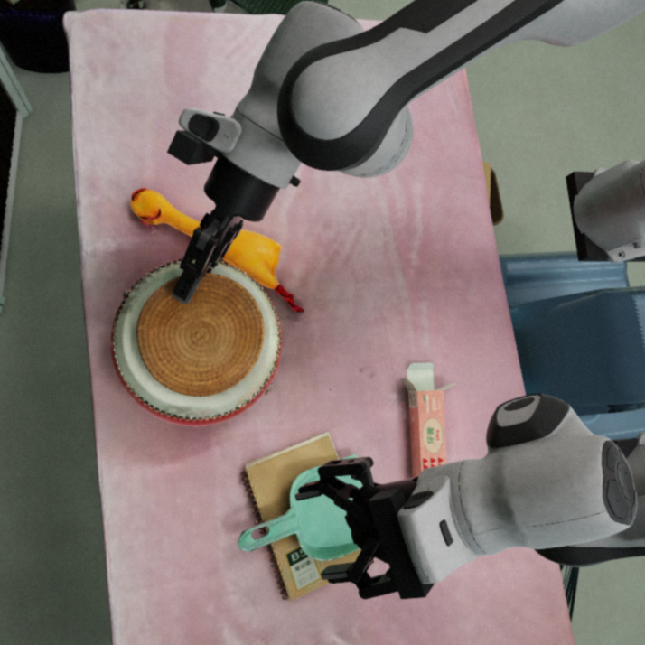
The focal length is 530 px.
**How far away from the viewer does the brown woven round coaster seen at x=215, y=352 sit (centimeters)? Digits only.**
65.7

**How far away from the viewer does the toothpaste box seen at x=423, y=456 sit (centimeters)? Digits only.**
81.4

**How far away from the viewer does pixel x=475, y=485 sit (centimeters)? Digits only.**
48.1

